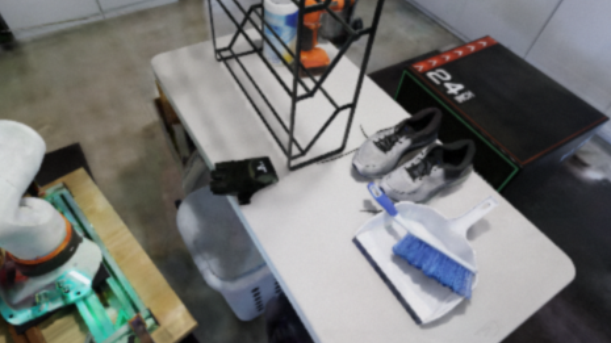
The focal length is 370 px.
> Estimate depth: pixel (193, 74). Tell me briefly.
117.6 centimeters, roughly.
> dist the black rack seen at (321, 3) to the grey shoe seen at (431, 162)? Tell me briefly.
roughly 49.0 centimeters
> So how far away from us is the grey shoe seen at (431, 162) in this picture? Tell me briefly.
Around 92.3 centimeters.
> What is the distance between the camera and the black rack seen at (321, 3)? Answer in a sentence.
That's 62.6 centimeters.
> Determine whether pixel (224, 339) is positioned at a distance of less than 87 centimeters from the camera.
no
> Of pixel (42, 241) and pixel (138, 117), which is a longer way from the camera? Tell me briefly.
Looks like pixel (138, 117).
